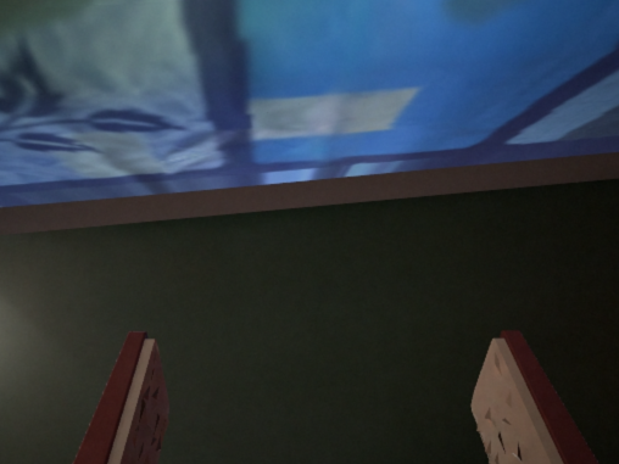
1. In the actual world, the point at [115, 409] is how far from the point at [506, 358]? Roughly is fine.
~7 centimetres
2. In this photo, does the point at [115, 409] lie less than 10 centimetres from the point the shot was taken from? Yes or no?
Yes
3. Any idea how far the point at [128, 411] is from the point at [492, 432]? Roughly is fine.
~7 centimetres
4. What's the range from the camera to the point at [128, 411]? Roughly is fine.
~9 centimetres
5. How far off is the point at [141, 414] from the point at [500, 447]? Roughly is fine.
~7 centimetres
